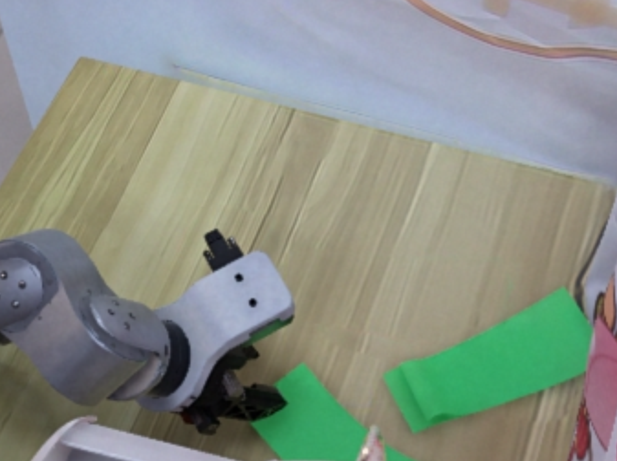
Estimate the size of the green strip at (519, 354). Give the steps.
Real span: about 15.9 cm
Edge pixels: (401, 410), (589, 322)
Apparent span = sqrt((589 - 401)^2 + (410 - 322)^2) = 208 px
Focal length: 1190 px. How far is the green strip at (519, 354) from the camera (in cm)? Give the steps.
Depth = focal length * real span / apparent span = 1190 * 15.9 / 208 = 91.0 cm
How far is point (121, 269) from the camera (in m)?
0.912
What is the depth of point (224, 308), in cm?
72.6
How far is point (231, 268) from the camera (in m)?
0.738
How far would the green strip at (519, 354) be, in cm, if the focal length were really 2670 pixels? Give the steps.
Depth = focal length * real span / apparent span = 2670 * 15.9 / 208 = 204.1 cm
